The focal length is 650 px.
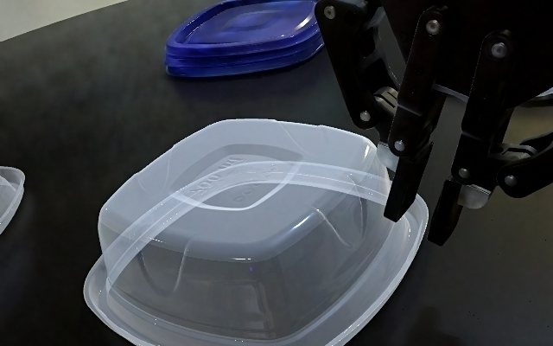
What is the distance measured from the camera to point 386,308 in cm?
32.1

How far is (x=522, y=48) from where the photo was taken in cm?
22.9

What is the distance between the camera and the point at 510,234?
1.153 ft

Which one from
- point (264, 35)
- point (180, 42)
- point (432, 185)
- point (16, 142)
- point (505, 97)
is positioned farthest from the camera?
point (180, 42)

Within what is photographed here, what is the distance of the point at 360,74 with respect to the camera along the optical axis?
27.3 cm

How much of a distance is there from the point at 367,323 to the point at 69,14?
1.22 metres

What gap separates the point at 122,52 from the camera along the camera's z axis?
779 mm

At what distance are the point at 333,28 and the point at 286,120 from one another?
0.26 m

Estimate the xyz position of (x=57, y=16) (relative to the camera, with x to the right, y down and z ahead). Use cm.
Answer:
(-45.3, -32.4, 133.8)

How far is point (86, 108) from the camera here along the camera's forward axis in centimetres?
63.9

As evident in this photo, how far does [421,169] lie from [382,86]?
4.2 cm

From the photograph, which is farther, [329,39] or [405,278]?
[405,278]

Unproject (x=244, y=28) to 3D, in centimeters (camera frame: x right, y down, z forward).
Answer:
(-3.3, -14.9, 67.1)

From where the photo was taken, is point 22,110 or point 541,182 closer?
point 541,182

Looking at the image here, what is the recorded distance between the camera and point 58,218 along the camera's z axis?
46.2 centimetres

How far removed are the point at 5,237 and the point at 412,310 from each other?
29.1 cm

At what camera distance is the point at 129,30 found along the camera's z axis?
2.811 feet
